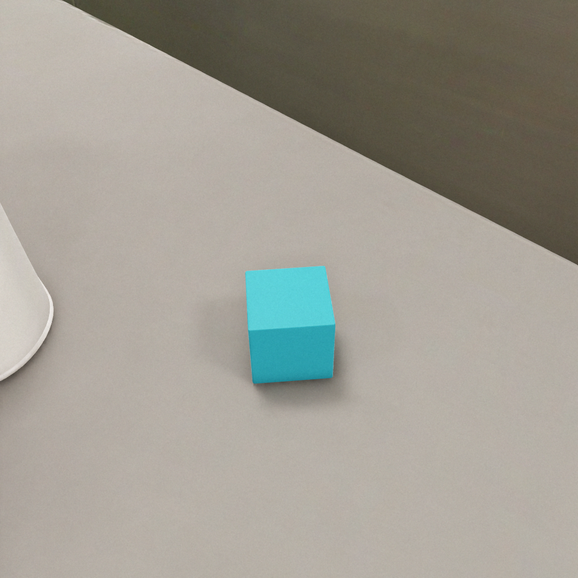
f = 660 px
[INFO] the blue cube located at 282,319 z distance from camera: 0.300 m.
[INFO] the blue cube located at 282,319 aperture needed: 0.040 m.
